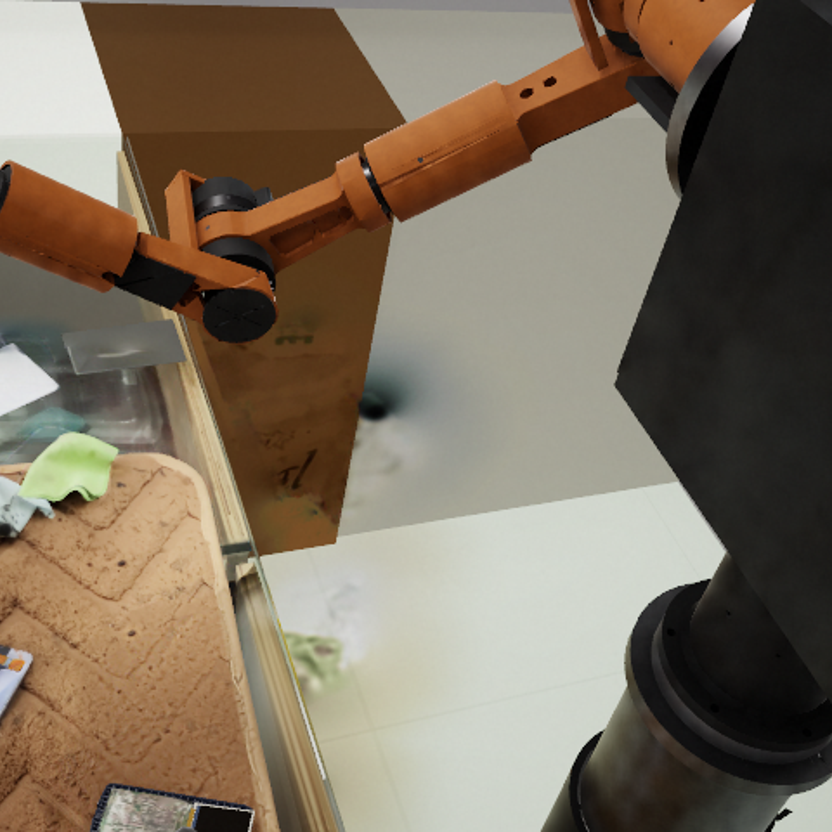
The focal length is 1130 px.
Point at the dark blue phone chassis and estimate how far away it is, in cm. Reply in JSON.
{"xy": [104, 799], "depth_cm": 83.3}
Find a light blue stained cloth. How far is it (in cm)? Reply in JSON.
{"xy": [4, 503], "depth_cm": 99.5}
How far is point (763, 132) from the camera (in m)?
0.57
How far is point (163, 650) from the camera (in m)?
0.94
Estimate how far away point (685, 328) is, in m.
0.65
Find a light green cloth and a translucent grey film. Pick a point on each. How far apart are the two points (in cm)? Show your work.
Light green cloth: pixel (63, 461), depth ≈ 105.1 cm
Translucent grey film: pixel (120, 338), depth ≈ 122.2 cm
Difference across the image ≈ 12.6 cm
Depth difference = 122.2 − 105.1 = 17.1 cm
Straight-line distance = √(difference across the image² + depth difference²) = √(12.6² + 17.1²) = 21.2 cm
